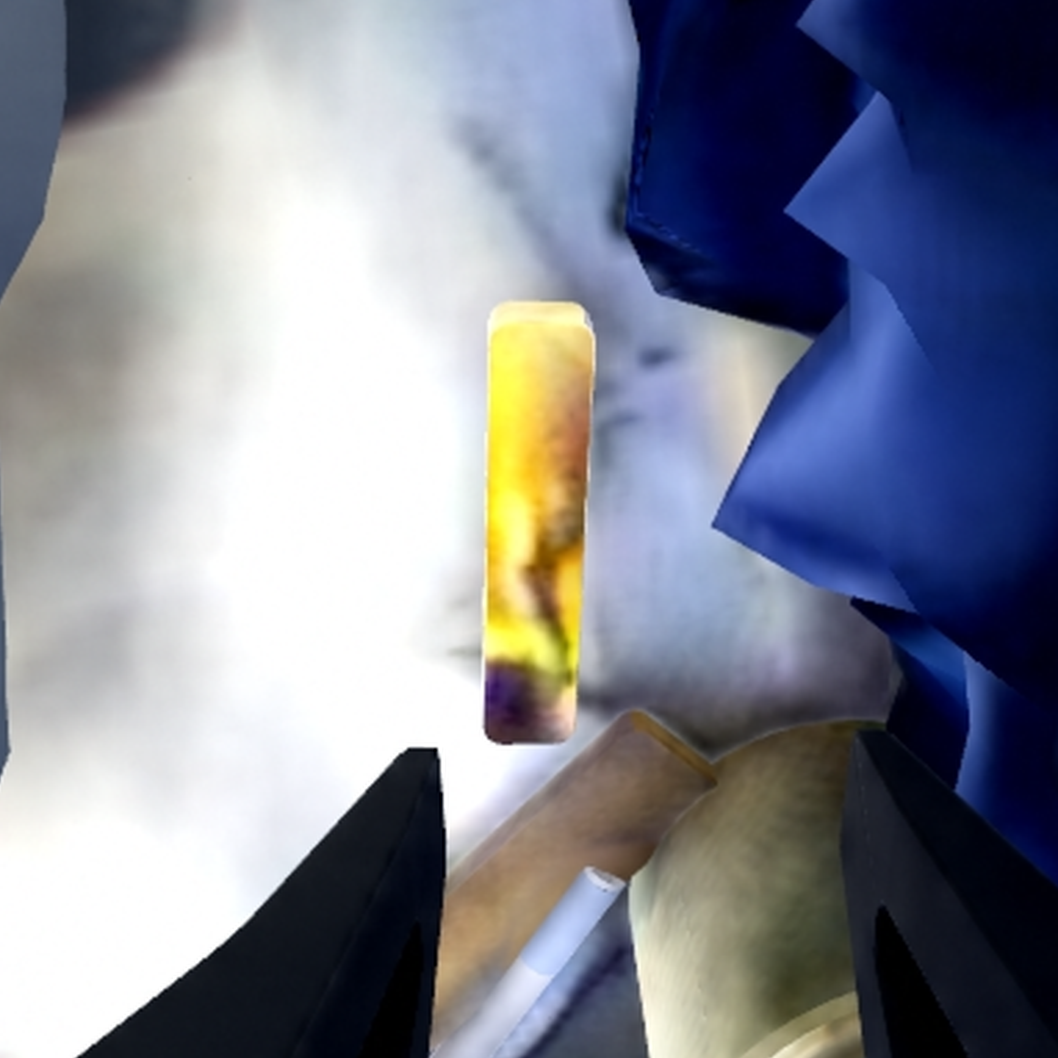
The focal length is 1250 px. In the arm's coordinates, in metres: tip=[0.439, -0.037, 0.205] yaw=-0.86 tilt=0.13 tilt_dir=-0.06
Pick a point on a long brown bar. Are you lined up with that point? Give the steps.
Long brown bar: pixel (630, 823)
Spot straight below the gripper: (570, 382)
Error right in the image ≈ 0.013 m
Error up in the image ≈ -0.100 m
Image right, in the arm's axes = (cos(yaw), sin(yaw)) = (cos(-0.86), sin(-0.86)) = (0.652, -0.758)
Image up, in the arm's axes = (-sin(yaw), cos(yaw)) = (0.758, 0.652)
Move = error right * image right + error up * image up = 0.013 * (0.652, -0.758) + (-0.100) * (0.758, 0.652) = (-0.067, -0.075) m
New position = tip + move = (0.439, -0.037) + (-0.067, -0.075) = (0.372, -0.112) m
Distance to move = sqrt((-0.067)^2 + (-0.075)^2) = 0.101 m
Lined up (within 0.02 m)? 0.101 >= 0.02, so no
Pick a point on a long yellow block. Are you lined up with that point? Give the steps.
Long yellow block: pixel (547, 547)
Spot straight below the gripper: (570, 382)
Error right in the image ≈ -0.003 m
Error up in the image ≈ -0.031 m
Image right, in the arm's axes = (cos(yaw), sin(yaw)) = (cos(-0.86), sin(-0.86)) = (0.652, -0.758)
Image up, in the arm's axes = (-sin(yaw), cos(yaw)) = (0.758, 0.652)
Move = error right * image right + error up * image up = -0.003 * (0.652, -0.758) + (-0.031) * (0.758, 0.652) = (-0.025, -0.018) m
New position = tip + move = (0.439, -0.037) + (-0.025, -0.018) = (0.414, -0.055) m
Distance to move = sqrt((-0.025)^2 + (-0.018)^2) = 0.031 m
Lined up (within 0.02 m)? 0.031 >= 0.02, so no
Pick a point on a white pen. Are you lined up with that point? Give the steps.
White pen: pixel (577, 904)
Spot straight below the gripper: (570, 382)
Error right in the image ≈ 0.002 m
Error up in the image ≈ -0.118 m
Image right, in the arm's axes = (cos(yaw), sin(yaw)) = (cos(-0.86), sin(-0.86)) = (0.652, -0.758)
Image up, in the arm's axes = (-sin(yaw), cos(yaw)) = (0.758, 0.652)
Move = error right * image right + error up * image up = 0.002 * (0.652, -0.758) + (-0.118) * (0.758, 0.652) = (-0.088, -0.078) m
New position = tip + move = (0.439, -0.037) + (-0.088, -0.078) = (0.351, -0.115) m
Distance to move = sqrt((-0.088)^2 + (-0.078)^2) = 0.118 m
Lined up (within 0.02 m)? 0.118 >= 0.02, so no
